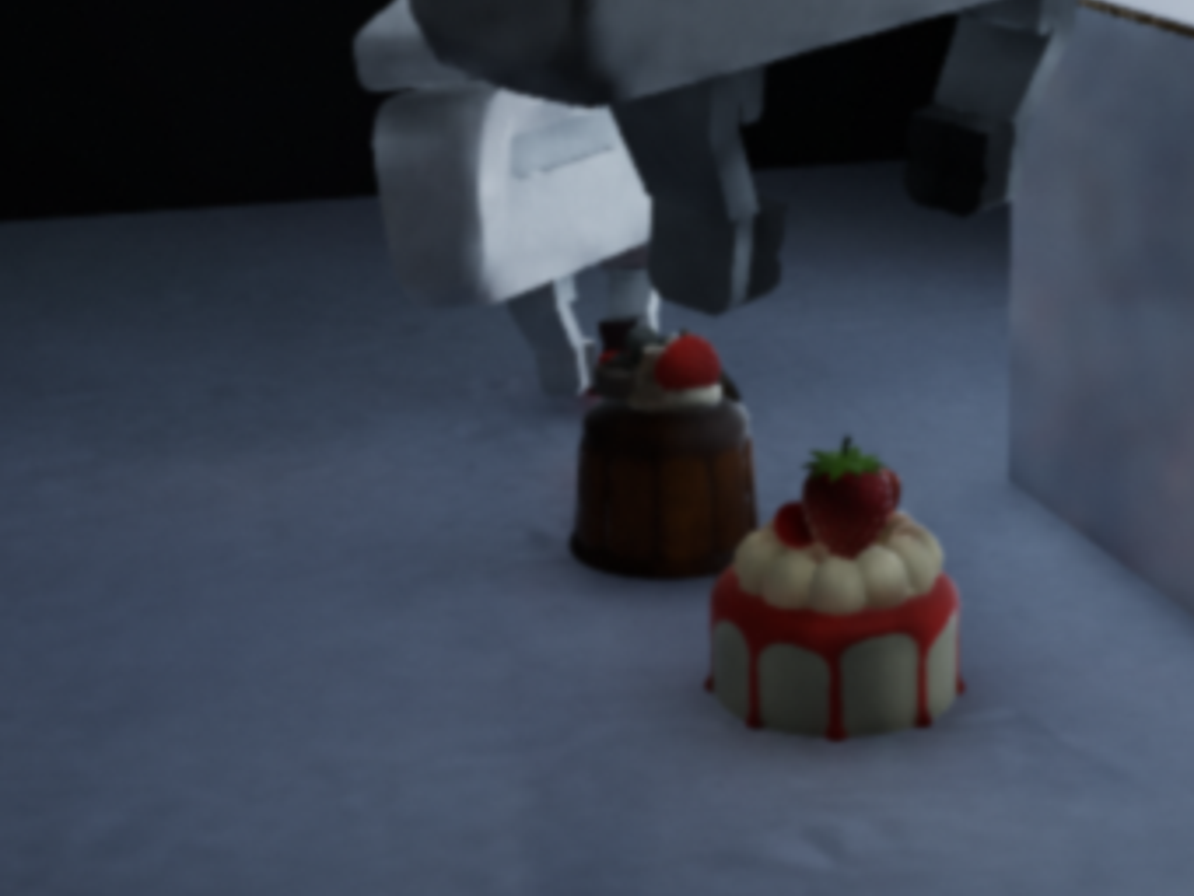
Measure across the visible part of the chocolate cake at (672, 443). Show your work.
Actual size ~ 7.6 cm
Endpoints: (658, 580), (685, 329)
Apparent size = sqrt((685 - 658)**2 + (580 - 329)**2) = 252 px
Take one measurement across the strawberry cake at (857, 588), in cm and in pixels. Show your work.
Actual size ~ 6.4 cm
Endpoints: (711, 599), (952, 581)
Apparent size = sqrt((952 - 711)**2 + (599 - 581)**2) = 242 px
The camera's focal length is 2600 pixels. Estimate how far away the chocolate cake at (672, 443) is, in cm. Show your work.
Distance from the camera = focal length * actual size / apparent size = 2600 * 7.6 / 252 = 78.4 cm
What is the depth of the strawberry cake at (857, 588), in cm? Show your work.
Distance from the camera = focal length * actual size / apparent size = 2600 * 6.4 / 242 = 68.8 cm
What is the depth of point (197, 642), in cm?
73.3
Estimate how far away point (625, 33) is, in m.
0.375
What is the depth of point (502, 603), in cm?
76.0
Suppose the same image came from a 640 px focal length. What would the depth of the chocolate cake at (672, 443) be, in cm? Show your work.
Distance from the camera = focal length * actual size / apparent size = 640 * 7.6 / 252 = 19.3 cm
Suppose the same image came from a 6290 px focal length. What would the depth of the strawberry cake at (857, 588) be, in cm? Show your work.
Distance from the camera = focal length * actual size / apparent size = 6290 * 6.4 / 242 = 166.3 cm
